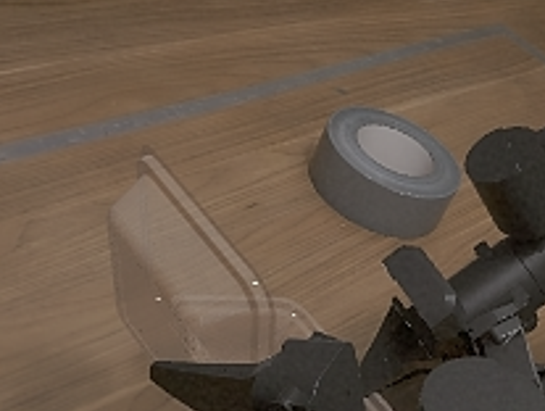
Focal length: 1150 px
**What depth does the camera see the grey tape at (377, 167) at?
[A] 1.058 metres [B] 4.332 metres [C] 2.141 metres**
A

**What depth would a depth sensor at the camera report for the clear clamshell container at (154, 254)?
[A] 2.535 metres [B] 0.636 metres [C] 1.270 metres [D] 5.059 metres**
B

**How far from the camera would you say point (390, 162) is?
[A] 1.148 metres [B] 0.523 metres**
A

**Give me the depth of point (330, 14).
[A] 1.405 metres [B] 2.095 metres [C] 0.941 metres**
A

